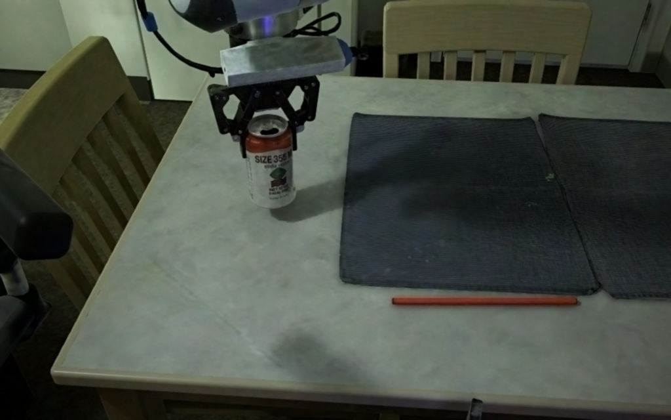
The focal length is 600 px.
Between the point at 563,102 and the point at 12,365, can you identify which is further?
the point at 12,365

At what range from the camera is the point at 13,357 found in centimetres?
139.0

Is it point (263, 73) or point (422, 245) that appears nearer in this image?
point (263, 73)

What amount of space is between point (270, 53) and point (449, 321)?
0.375 metres

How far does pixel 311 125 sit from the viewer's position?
108.3cm

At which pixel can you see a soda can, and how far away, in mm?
(262, 158), 791 mm

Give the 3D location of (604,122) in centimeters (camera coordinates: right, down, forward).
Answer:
(48.8, -15.9, 109.3)

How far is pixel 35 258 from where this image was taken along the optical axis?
0.351 m

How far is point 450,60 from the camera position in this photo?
1.273 m

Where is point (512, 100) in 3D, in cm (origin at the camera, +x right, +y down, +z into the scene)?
(34.1, -21.0, 116.0)

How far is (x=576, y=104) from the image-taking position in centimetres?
115.0

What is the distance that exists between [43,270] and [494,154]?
57.69 inches

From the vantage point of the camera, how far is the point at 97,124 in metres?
2.536

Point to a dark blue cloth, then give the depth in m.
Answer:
[466,205], 0.899 m

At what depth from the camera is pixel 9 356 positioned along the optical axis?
137.4 centimetres

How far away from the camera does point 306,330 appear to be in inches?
28.10

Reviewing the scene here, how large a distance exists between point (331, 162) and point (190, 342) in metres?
0.406

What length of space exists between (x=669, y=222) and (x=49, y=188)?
0.881 metres

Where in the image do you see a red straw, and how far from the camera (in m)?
[397, 300], 0.741 m

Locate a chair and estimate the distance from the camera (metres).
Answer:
(63, 119), 0.906 metres
